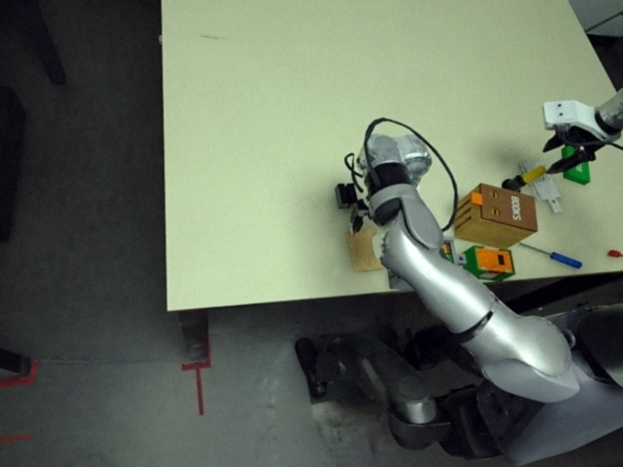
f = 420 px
### Estimate the true distance between the point at (581, 357) and the grey crate located at (461, 261).
27.2 centimeters.

### Relative to the camera, is the grey crate located at (461, 261) farther off than the sliding lid located at (544, 185)? Write 1 for yes and 0 for no.
0

### Depth of the point at (161, 321) from the viewer?
138.4 centimeters.

### How far back from the lens is the orange book located at (496, 263)?
78.7 centimeters.

### Compare the depth of the large crate located at (506, 225) and the point at (465, 33); which is closer to the camera?
The large crate located at (506, 225).

### i need the depth for the point at (285, 256)
74.2 centimeters.

### Quick check: how far is the orange book located at (496, 263) from the large crate located at (506, 225)?
7.3 centimeters.

